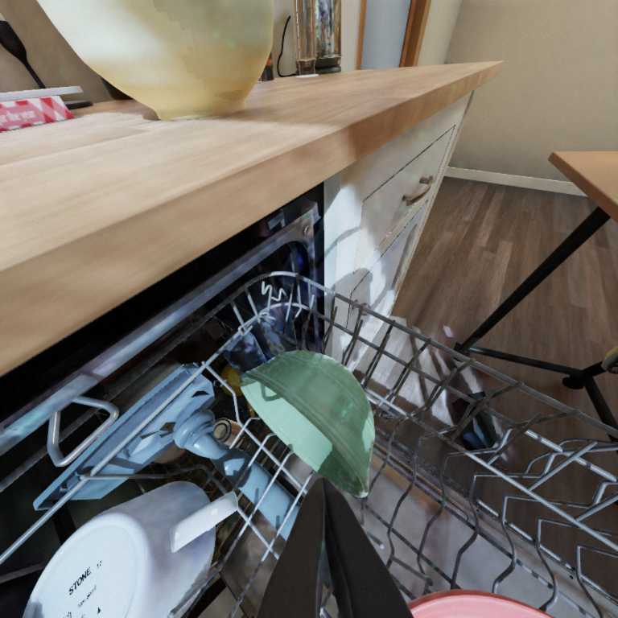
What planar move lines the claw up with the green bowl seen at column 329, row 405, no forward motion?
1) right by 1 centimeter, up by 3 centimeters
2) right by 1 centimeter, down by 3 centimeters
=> 1
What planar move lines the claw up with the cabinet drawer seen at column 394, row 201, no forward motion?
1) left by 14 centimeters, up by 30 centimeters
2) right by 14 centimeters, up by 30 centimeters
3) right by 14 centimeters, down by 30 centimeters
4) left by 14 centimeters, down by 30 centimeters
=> 2
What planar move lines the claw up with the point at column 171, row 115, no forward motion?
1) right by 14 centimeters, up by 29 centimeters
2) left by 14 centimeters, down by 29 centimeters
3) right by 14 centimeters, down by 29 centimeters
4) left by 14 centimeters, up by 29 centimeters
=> 4
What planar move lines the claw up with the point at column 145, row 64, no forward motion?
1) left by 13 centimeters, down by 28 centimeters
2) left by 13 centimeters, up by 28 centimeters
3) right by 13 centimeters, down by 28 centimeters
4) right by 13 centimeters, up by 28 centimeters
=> 2
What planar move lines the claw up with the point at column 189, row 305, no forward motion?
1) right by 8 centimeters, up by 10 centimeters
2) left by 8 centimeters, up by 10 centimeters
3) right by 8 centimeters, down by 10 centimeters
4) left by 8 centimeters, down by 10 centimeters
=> 2
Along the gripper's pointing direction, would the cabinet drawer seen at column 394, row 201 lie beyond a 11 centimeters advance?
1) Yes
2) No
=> 1
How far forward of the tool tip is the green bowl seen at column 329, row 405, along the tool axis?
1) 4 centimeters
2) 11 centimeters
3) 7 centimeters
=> 1
